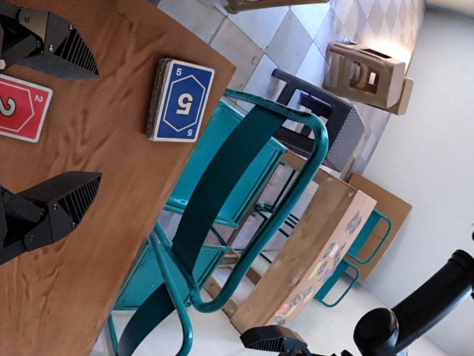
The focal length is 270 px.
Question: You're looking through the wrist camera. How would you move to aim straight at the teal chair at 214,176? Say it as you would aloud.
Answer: Seven centimetres to the right and ten centimetres down

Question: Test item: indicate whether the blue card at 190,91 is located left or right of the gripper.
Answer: Right

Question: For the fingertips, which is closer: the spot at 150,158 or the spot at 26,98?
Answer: The spot at 26,98

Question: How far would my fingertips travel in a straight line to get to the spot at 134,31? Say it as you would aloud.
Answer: Eleven centimetres

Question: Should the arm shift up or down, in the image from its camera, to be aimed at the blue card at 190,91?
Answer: Up

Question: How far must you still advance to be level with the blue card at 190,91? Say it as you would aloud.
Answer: Ten centimetres

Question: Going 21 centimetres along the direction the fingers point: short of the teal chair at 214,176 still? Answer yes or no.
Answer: Yes

